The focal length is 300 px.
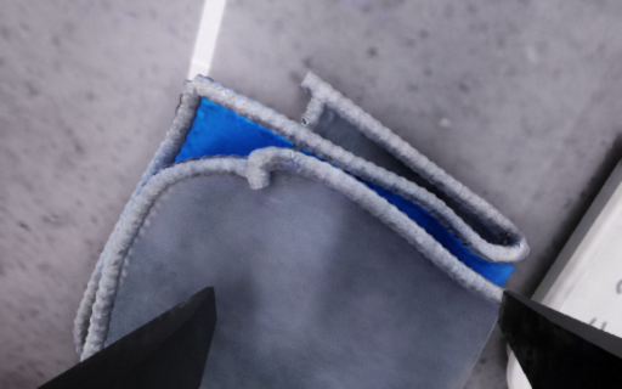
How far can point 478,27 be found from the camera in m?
0.100

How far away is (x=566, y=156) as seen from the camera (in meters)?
0.114

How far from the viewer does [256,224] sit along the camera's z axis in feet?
0.318

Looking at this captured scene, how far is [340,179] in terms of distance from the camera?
0.286ft

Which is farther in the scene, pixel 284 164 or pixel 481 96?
pixel 481 96

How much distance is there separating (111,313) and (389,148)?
110 mm

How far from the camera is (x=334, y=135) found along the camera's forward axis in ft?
0.344

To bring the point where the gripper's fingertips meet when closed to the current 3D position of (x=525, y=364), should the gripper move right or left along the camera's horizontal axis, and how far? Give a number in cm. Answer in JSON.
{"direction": "right", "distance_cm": 3.6}

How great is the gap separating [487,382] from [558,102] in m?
0.125

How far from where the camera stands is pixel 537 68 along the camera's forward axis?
4.12 inches

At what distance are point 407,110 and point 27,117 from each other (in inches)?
4.88

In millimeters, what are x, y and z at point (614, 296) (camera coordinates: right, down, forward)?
(130, 43, 130)

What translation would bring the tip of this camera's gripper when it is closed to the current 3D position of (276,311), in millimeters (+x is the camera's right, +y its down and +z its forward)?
(-24, 12, 30)

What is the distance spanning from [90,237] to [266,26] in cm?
9.5

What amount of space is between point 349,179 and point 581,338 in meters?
0.059

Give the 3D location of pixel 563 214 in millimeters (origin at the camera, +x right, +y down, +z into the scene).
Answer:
(100, 8, 121)

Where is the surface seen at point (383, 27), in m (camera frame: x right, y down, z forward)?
(0.023, -0.054, 0.097)

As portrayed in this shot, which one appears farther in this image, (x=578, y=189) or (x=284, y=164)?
(x=578, y=189)

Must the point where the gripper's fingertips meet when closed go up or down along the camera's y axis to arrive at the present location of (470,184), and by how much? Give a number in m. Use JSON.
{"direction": "up", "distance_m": 0.033}

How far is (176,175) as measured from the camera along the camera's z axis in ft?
0.296

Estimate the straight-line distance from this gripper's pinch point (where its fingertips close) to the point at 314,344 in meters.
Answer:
0.045

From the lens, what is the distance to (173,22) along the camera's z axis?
9.3cm

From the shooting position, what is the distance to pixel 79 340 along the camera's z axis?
0.370 feet

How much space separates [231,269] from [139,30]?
8.0 cm

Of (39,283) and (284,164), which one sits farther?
(39,283)
